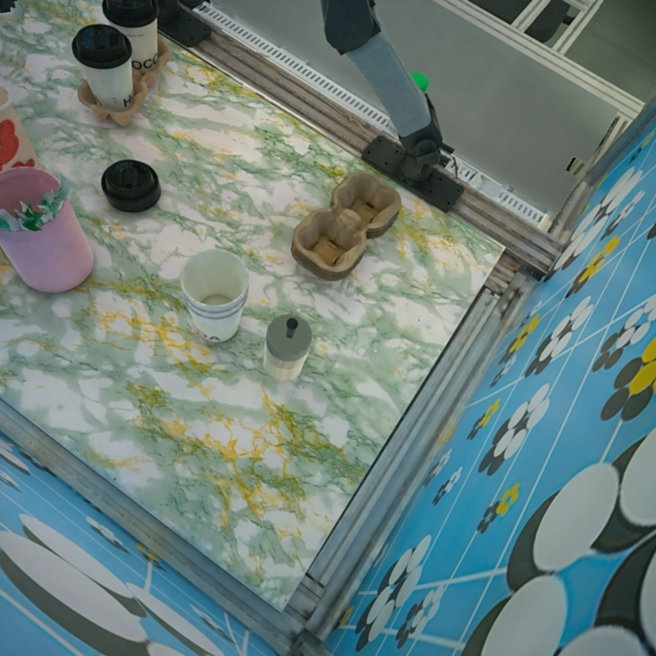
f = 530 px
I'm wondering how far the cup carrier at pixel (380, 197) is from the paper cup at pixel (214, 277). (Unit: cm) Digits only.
33.3

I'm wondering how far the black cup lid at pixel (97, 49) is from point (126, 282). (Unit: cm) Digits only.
36.2

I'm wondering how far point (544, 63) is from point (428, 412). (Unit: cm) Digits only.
92.2

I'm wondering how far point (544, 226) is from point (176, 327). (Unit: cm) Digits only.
70.1

